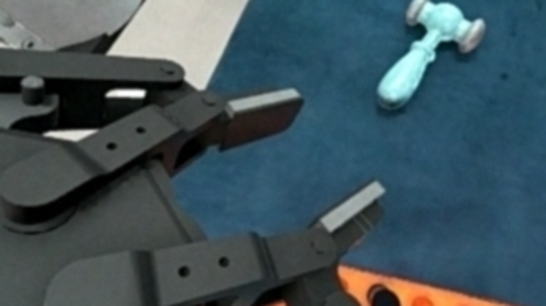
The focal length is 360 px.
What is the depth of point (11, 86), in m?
0.10
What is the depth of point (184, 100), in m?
0.12
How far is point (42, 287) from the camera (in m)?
0.07
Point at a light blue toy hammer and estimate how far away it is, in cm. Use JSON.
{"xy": [396, 91], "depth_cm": 33.0}
